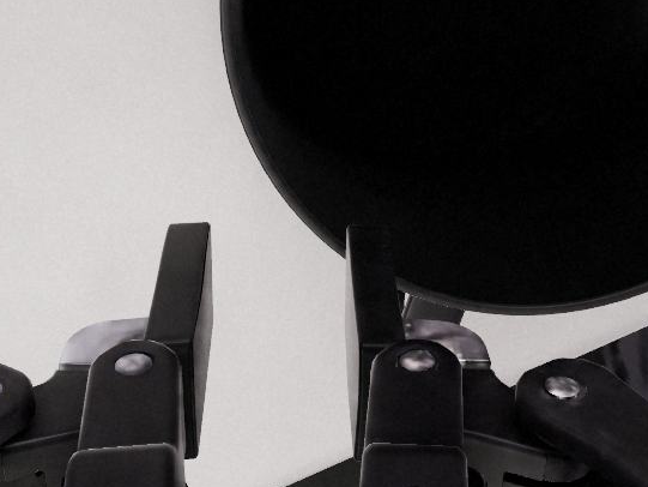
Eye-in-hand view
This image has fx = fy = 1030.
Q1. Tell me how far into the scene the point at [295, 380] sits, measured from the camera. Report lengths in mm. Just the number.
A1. 320

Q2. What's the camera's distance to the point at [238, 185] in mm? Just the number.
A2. 294

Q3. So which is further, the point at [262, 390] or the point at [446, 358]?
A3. point at [262, 390]

